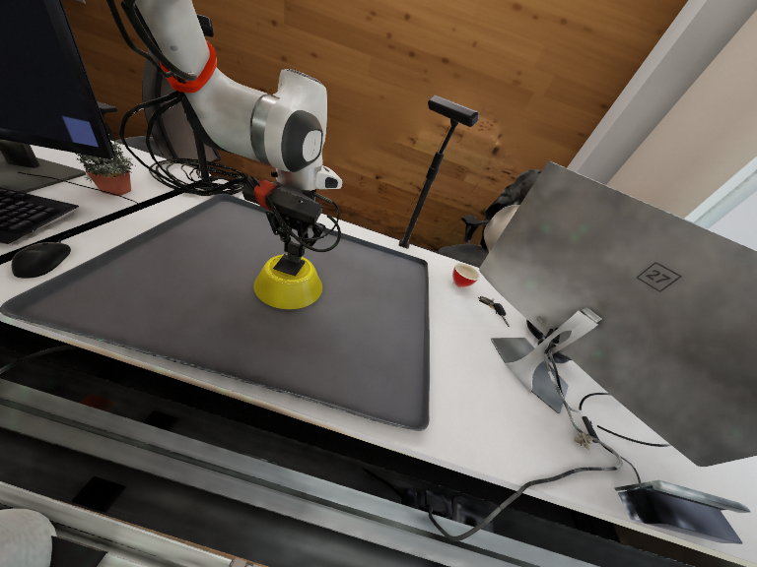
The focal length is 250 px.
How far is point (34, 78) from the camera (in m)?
0.55
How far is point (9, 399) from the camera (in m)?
0.47
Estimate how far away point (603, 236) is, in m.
0.53
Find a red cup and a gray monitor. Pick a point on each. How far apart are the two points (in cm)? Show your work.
Red cup: at (462, 279), depth ~ 85.6 cm
Gray monitor: at (616, 320), depth ~ 53.0 cm
Offset across the image ~ 23.9 cm
Depth offset = 85.6 - 53.0 = 32.6 cm
Distance = sqrt(offset across the image**2 + depth offset**2) = sqrt(23.9**2 + 32.6**2) = 40.4 cm
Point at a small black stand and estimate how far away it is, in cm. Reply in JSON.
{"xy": [287, 262], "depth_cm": 63.4}
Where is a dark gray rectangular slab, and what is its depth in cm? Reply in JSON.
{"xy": [211, 303], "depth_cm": 57.1}
